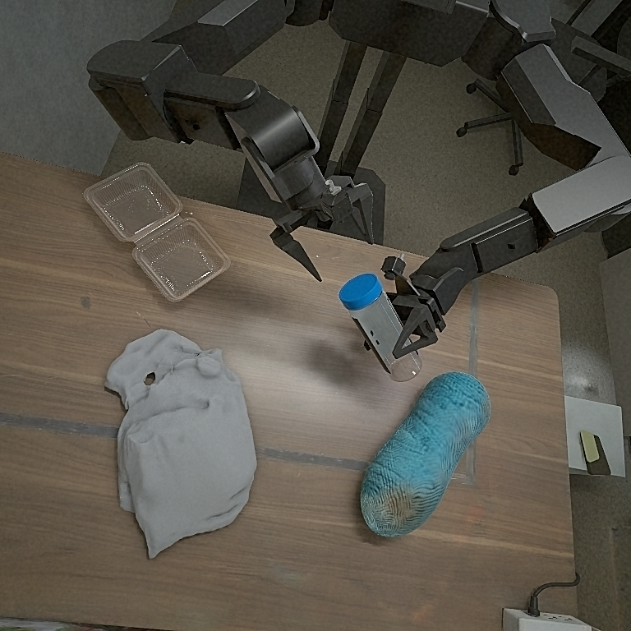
Question: Please report the distance between the lens and the clear clamshell container @ 167,238. Report lengths in centimetres. Digits only.
Answer: 75.3

Question: Would you say the point at 160,51 is behind the point at 438,229, depth-wise, from the camera's view? Answer yes or no.
Answer: No

Question: Camera-to-blue yarn @ 411,499 range (centimetres)? Digits only.
Answer: 62.4

Question: Can you tell how far the bottle @ 379,331 is from the camera (centimetres)? Digits only.
Answer: 58.9

